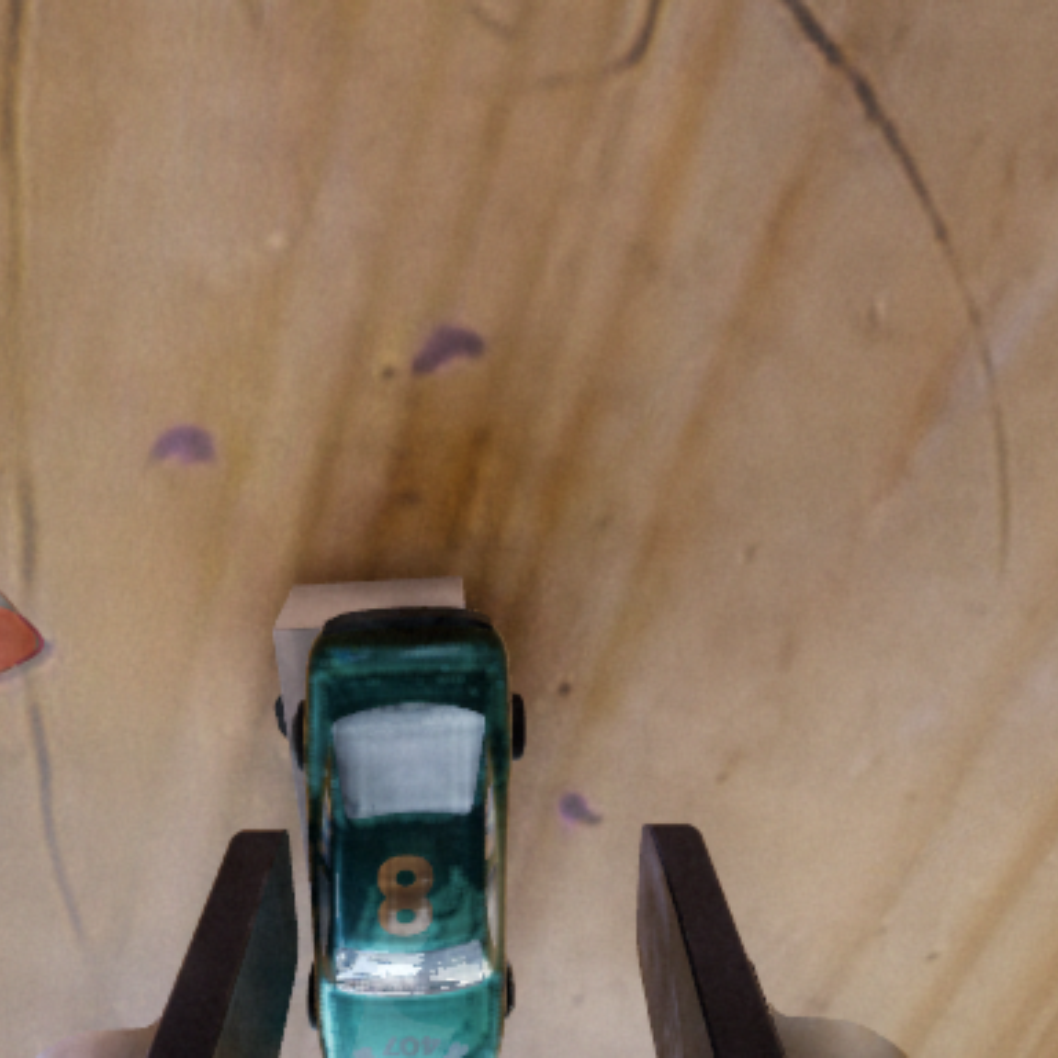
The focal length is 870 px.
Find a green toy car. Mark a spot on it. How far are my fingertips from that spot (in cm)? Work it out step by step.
Where the fingertips would meet: at (471, 880), depth ≈ 11.5 cm
Green toy car: at (403, 858), depth ≈ 9.9 cm
Ahead = object depth − fingertip depth = 9.9 − 11.5 = -1.6 cm
Right of the fingertips ≈ -0.8 cm
Down from the fingertips ≈ -0.9 cm
Total distance = √(ahead² + right² + down²) = √((-1.6)² + (-0.8)² + (-0.9)²) = 2.0 cm
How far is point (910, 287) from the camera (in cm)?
11.4
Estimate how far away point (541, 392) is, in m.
0.12
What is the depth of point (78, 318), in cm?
11.3
